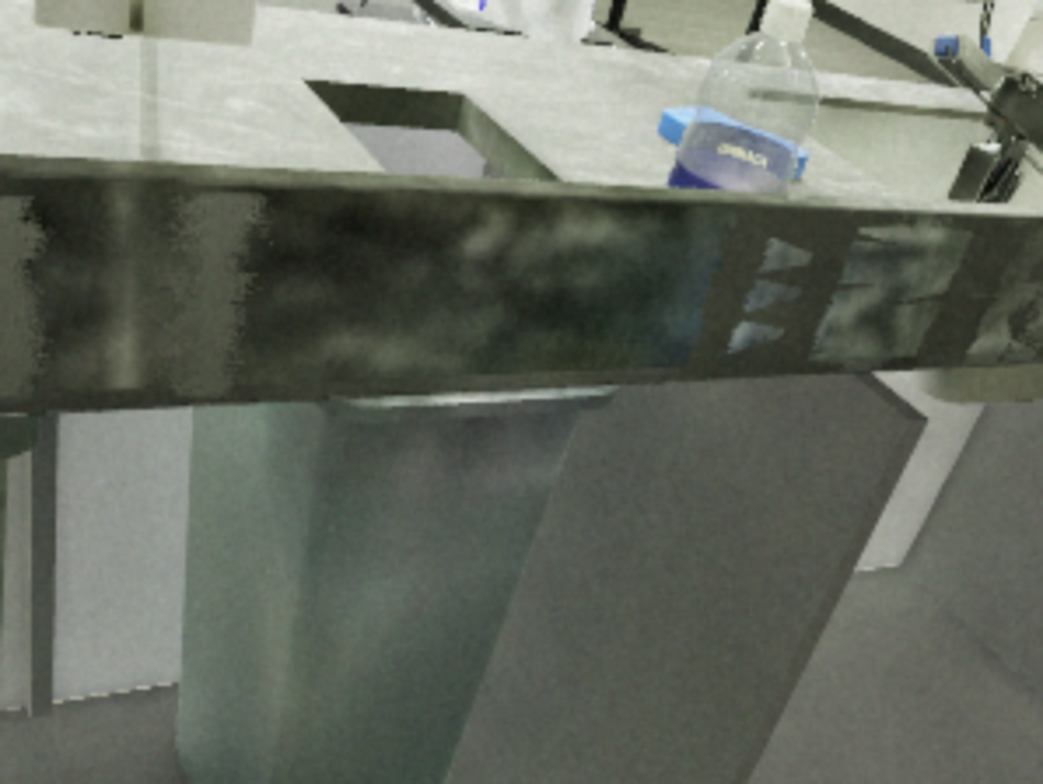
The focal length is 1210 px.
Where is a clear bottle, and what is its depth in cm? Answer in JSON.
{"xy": [761, 124], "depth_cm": 62.3}
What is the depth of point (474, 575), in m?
0.945
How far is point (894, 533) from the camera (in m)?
1.971
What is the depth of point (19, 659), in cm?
130.4
